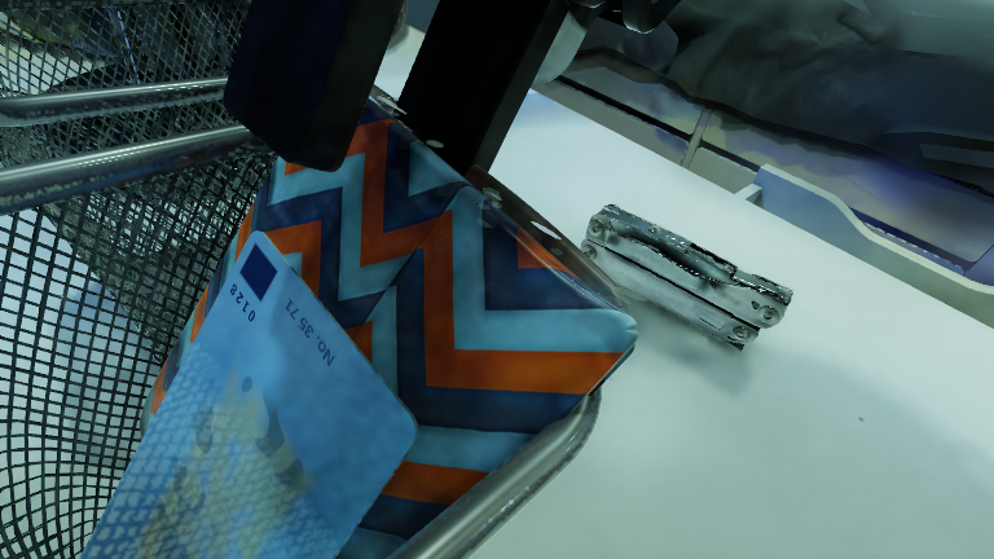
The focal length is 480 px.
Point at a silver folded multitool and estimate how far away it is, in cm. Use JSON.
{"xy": [608, 238], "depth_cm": 23.7}
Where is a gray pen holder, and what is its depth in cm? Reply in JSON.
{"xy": [111, 172], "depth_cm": 9.1}
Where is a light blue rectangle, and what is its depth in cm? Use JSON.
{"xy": [264, 431], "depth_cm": 8.5}
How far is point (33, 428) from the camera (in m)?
0.163
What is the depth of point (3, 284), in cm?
8.8
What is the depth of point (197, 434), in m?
0.095
